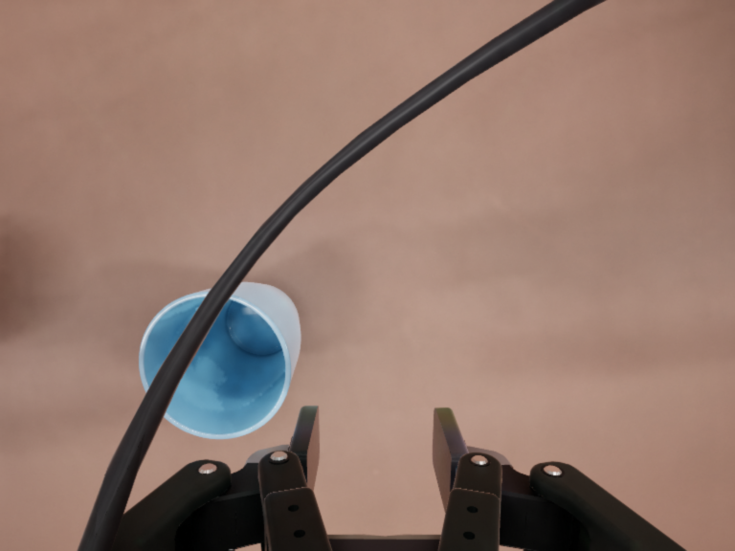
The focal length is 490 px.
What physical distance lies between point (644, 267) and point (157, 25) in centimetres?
37.4

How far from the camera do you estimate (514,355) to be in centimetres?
35.8

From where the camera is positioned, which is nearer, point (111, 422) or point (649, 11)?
point (649, 11)

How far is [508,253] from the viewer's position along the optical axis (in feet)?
1.142

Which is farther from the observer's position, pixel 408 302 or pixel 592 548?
pixel 408 302

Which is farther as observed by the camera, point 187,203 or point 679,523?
point 679,523

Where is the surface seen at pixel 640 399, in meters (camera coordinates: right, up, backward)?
(0.199, -0.090, -0.361)

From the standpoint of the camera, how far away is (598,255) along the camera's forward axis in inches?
13.66

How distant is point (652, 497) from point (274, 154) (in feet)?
1.233

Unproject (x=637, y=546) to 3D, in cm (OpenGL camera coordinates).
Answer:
(5.7, -5.8, -10.5)

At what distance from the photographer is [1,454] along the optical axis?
37.6 cm

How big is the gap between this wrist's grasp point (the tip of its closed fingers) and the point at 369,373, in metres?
0.175

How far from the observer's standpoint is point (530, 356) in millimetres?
358

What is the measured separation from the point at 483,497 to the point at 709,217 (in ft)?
1.056

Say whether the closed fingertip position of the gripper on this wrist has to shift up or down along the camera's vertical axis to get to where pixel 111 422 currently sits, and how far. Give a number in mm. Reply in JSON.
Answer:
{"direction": "down", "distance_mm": 52}

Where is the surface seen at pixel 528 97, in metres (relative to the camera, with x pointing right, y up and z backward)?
(0.109, 0.120, -0.333)

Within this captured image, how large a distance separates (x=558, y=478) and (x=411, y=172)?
0.246 metres

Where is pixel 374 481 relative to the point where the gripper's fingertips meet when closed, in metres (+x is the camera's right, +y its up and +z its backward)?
(0.003, -0.098, -0.186)

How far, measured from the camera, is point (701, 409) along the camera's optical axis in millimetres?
361

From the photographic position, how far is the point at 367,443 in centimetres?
36.9

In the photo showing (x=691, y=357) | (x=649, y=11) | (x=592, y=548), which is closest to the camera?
(x=592, y=548)

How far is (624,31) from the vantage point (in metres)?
0.327

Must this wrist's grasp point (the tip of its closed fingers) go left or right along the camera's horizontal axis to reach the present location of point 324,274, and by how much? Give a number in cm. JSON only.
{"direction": "left", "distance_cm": 3.2}

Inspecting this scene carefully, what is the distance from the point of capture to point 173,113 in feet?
1.114

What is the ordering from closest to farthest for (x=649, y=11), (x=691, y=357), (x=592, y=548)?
(x=592, y=548) < (x=649, y=11) < (x=691, y=357)

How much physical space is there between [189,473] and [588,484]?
0.345 ft

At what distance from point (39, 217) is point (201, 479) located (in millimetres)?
307
